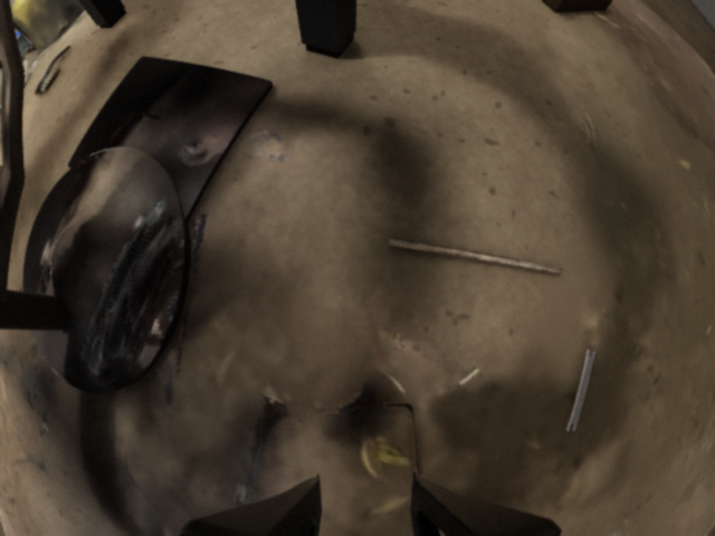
In this picture, how far from the camera is the long rod @ (459, 251)?
A. 139 millimeters B. 292 millimeters
Answer:
B
In this picture, how far from the camera is the spot at (67, 346)?
A. 249 millimeters B. 58 millimeters C. 120 millimeters
Answer:
A
In this picture, how far from the camera is the wheel stand @ (106, 200)?
A. 275 millimeters B. 2342 millimeters C. 561 millimeters D. 1146 millimeters
Answer:
A
In this picture, how far from the camera is the spot at (307, 496)?
A. 11 millimeters B. 83 millimeters C. 43 millimeters D. 22 millimeters
Answer:
B
In this picture, how far from the camera is the spot at (242, 82)?
A. 316 millimeters B. 531 millimeters
Answer:
A
